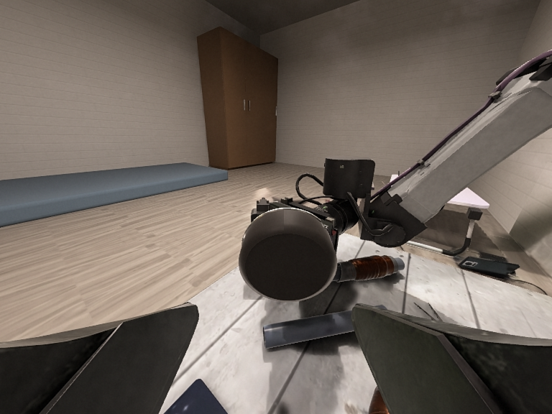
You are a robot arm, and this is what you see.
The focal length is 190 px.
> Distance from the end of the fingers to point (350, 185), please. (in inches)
8.8
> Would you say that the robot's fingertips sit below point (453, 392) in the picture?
no
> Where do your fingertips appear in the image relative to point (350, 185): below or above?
below
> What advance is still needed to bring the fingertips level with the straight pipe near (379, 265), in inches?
7.6
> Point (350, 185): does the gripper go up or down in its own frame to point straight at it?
up
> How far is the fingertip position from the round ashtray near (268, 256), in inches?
1.9
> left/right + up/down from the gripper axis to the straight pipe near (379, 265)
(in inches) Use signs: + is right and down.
7.3, 5.2
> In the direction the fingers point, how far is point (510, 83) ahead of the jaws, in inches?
7.0
